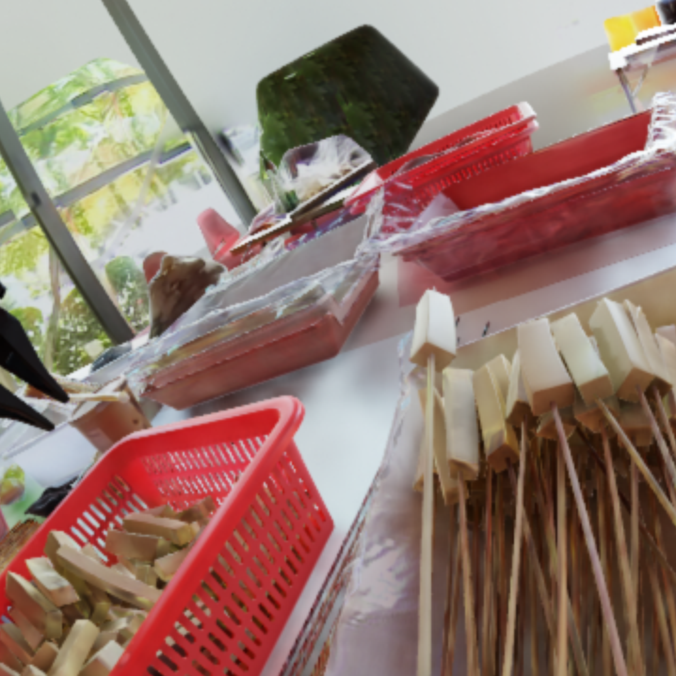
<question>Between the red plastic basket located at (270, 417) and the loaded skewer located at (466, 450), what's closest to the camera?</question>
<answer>The loaded skewer.</answer>
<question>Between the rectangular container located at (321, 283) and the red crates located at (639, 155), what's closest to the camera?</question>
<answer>The red crates.</answer>
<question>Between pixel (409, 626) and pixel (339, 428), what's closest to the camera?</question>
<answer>Pixel (409, 626).</answer>
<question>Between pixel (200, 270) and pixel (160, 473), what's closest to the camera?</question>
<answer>Pixel (160, 473).</answer>
